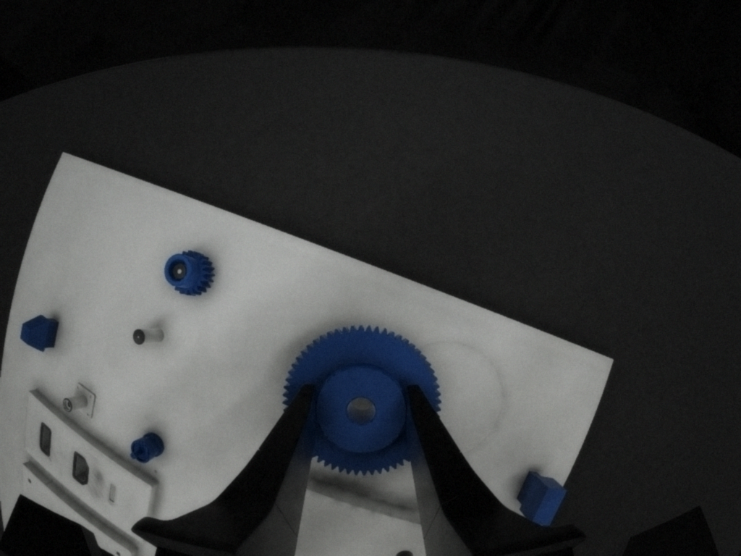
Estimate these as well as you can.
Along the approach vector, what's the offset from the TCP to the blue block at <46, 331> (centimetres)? about 3.0 cm
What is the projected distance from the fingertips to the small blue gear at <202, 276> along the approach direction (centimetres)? about 5.2 cm
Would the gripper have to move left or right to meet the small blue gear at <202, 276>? left
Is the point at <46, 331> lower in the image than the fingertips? no
